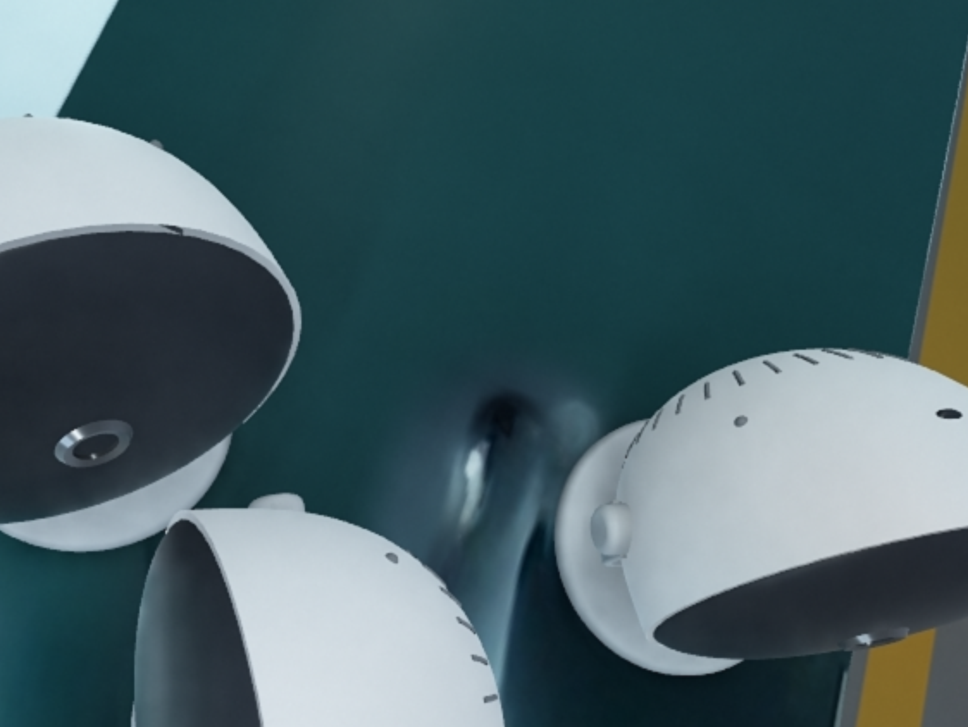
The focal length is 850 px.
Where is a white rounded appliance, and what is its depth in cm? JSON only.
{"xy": [7, 390], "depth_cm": 16.9}
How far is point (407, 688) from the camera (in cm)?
16.4
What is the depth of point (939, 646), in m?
1.225
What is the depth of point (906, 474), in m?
0.191
